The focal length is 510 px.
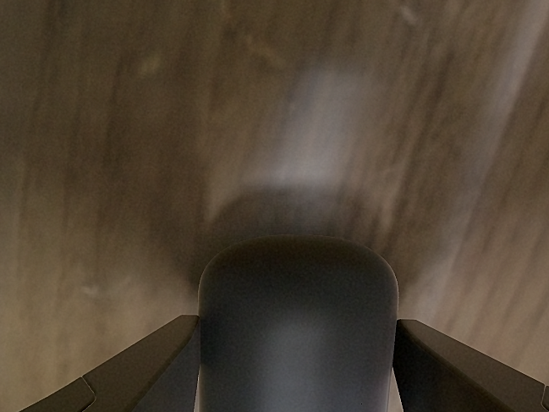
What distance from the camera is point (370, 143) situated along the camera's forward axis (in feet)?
0.366

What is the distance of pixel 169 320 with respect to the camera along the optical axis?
121 millimetres

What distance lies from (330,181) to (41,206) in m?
0.065

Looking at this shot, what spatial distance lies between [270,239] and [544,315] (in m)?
0.071

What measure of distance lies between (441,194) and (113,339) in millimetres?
84

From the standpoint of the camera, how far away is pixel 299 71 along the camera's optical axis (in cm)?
10.7

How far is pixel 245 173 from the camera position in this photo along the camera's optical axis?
0.369ft

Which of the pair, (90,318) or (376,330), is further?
(90,318)

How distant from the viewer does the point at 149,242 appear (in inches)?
4.57

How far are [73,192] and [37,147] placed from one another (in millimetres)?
12

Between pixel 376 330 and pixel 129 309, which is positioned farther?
pixel 129 309

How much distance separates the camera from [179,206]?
0.374 feet

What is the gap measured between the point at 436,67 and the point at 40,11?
0.083 metres

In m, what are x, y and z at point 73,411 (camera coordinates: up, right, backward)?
(-0.025, -0.024, -0.062)

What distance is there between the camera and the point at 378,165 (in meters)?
0.113

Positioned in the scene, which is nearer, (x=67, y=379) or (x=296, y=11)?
(x=296, y=11)

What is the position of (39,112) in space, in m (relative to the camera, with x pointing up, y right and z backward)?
(0.020, -0.050, -0.108)

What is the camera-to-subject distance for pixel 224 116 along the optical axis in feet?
0.359

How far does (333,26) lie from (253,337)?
6.4 centimetres

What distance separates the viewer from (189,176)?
4.43 inches

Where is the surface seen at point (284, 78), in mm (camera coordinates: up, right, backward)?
(27, 2, -108)
